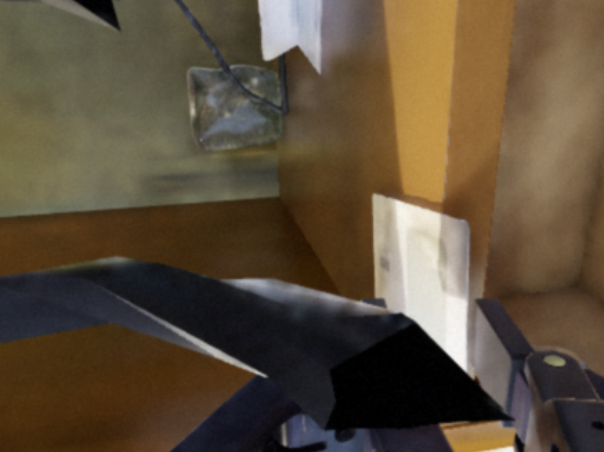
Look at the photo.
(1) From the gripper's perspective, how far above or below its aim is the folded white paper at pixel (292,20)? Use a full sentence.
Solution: In the gripper's frame, the folded white paper at pixel (292,20) sits relative to its pointing line, up or down, at 102 mm up.
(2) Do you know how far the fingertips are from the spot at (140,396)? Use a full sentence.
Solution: The gap from the gripper tips to the spot at (140,396) is around 136 mm.
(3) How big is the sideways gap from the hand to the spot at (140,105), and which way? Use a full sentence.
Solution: For the fingers to line up with the spot at (140,105), the hand should shift 202 mm to the left.
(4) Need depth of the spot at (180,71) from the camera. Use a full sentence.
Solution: As far as I can tell, the spot at (180,71) is 486 mm from the camera.
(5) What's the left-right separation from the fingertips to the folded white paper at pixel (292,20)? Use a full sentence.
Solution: The left/right displacement of the folded white paper at pixel (292,20) relative to the tool tip is 57 mm to the left.
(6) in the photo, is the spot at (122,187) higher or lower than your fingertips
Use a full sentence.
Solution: The spot at (122,187) is higher in the photo.
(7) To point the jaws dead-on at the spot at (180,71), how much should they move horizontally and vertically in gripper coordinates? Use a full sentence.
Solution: To center the spot at (180,71) on the tool axis, the gripper moves 165 mm to the left and 70 mm up.
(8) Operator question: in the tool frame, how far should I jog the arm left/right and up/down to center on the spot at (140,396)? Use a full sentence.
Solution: To center the spot at (140,396) on the tool axis, the gripper moves 113 mm to the left and 58 mm down.
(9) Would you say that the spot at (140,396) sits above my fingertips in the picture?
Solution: No.
